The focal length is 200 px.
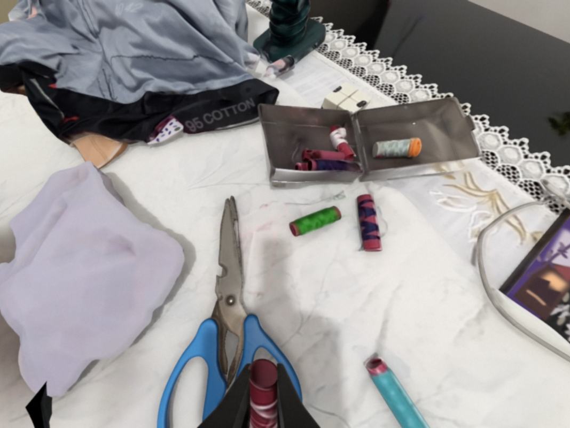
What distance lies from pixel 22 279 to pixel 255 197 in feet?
0.635

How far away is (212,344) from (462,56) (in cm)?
52.3

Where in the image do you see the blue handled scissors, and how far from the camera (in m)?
[224, 316], 0.164 m

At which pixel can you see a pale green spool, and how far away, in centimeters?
(384,146), 22.2 centimeters

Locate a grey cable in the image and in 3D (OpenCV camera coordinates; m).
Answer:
(480, 258), at (0.170, 0.039, 0.188)

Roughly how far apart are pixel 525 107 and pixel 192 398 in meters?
0.515

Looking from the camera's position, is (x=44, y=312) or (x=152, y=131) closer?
(x=44, y=312)

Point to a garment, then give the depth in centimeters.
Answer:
(213,107), 24.1 centimeters

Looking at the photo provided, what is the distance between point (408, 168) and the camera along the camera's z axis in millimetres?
210

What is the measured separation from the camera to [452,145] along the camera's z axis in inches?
9.51

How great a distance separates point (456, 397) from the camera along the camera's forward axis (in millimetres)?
161

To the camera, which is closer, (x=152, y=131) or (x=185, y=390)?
(x=185, y=390)

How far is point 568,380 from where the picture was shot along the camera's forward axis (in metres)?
0.157

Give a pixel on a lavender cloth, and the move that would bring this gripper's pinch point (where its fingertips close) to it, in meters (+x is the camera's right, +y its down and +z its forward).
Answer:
(77,275), offset (-0.145, -0.036, 0.037)

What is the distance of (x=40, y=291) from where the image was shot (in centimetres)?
13.1

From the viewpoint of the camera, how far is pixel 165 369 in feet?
0.508

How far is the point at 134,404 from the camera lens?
145 mm

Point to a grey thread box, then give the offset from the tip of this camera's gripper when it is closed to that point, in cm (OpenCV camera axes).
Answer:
[294,128], offset (1.9, -17.8, 12.2)

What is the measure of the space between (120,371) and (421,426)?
0.227 m

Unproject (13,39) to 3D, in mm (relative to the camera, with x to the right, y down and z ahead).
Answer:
(-273, -174, 178)

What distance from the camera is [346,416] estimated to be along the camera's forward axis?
0.153 m

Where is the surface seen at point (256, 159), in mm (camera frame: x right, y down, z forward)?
(-38, -67, 238)

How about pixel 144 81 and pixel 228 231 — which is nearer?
pixel 228 231
